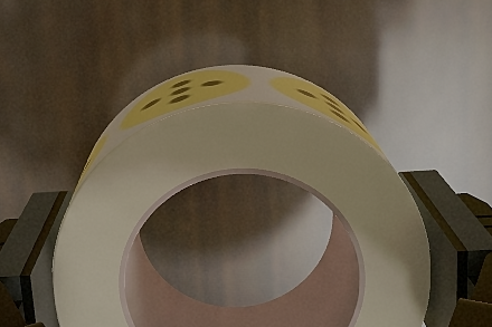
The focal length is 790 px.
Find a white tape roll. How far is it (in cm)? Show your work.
Location: (323, 154)
Edge pixels: (70, 200), (413, 200)
Apparent size = 413 − 70 = 343 px
Real size ≈ 5.6 cm
Depth = focal length × real size ÷ apparent size = 790 × 5.6 ÷ 343 = 12.9 cm
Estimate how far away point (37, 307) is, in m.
0.120
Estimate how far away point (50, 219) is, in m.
0.136
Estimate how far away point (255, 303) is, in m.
0.187
